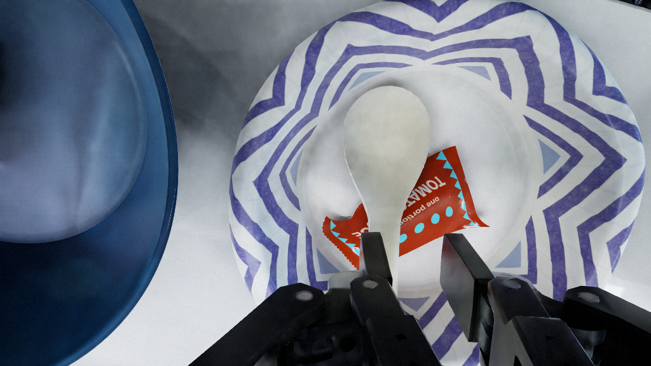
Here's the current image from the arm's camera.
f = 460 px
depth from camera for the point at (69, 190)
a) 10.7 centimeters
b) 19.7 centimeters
b) 19.7 centimeters
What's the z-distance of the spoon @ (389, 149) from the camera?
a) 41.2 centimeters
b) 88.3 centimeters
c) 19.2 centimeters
c) 19.2 centimeters
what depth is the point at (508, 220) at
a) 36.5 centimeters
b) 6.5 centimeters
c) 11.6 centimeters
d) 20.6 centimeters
d) 20.6 centimeters
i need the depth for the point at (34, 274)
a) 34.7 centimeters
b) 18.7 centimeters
b) 18.7 centimeters
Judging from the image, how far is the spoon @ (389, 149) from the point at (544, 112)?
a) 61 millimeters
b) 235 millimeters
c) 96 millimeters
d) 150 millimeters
a) 61 millimeters
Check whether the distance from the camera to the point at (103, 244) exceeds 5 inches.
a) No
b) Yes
b) Yes
